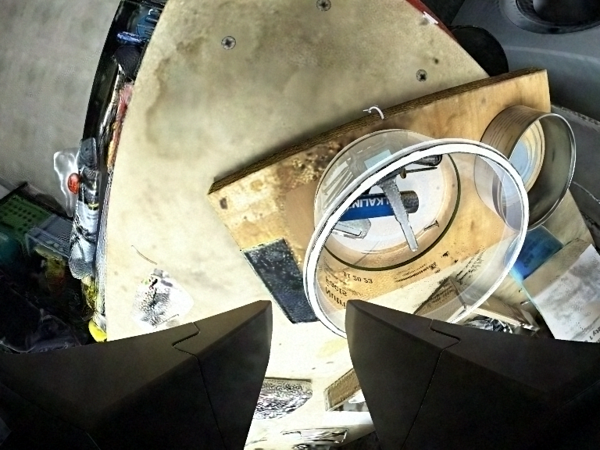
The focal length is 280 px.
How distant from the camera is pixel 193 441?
1.09 inches

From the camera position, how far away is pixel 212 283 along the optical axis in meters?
0.225

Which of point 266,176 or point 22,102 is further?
point 22,102

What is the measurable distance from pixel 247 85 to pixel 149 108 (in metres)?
0.064

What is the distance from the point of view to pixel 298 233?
17.9 cm

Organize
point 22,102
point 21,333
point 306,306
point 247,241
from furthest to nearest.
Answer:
1. point 22,102
2. point 21,333
3. point 306,306
4. point 247,241

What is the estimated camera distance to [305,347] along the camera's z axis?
11.31 inches

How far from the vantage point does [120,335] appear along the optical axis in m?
0.264

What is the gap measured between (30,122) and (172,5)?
1.527 m

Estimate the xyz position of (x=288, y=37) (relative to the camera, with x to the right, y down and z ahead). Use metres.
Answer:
(-0.006, -0.105, 0.130)

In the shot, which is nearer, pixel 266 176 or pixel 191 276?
pixel 266 176

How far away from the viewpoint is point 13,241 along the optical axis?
0.766 m

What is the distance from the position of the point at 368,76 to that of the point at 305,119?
4.8 cm

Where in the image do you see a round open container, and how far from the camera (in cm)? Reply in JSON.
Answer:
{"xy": [505, 129], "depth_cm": 12.9}

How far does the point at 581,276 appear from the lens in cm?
14.2

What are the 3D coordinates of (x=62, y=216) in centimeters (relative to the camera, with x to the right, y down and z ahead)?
(-118.7, -4.5, 101.3)

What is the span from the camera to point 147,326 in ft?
0.823

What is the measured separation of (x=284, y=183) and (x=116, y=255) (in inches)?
6.43
